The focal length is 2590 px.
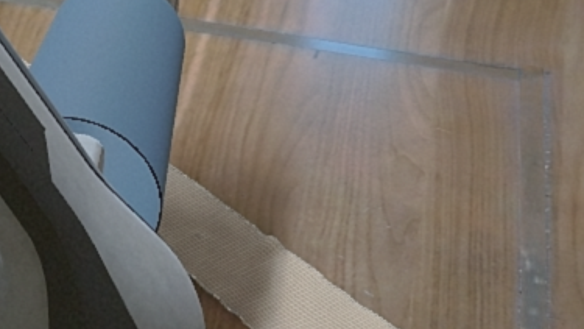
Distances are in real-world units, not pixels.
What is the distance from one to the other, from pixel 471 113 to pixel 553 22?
17.2 centimetres

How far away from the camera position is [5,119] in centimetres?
95.1

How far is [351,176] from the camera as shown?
1744 millimetres

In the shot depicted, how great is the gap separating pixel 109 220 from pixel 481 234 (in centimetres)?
73.9

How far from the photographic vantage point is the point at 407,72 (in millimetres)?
1882

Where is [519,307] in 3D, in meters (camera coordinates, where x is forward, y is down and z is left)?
(1.629, 0.090, -0.143)

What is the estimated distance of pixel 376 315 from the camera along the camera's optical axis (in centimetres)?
159.9

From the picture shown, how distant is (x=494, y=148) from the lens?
1800 mm

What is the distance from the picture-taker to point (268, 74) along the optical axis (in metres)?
1.86

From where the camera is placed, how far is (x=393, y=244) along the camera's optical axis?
66.02 inches

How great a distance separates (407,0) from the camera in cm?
198.2

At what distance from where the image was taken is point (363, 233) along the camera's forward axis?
1684 millimetres

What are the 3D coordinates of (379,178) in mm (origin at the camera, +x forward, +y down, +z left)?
(1747, 9, -59)

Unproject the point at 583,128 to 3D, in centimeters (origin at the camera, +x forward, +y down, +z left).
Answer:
(184.0, -2.5, -20.7)

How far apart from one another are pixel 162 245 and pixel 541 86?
907mm
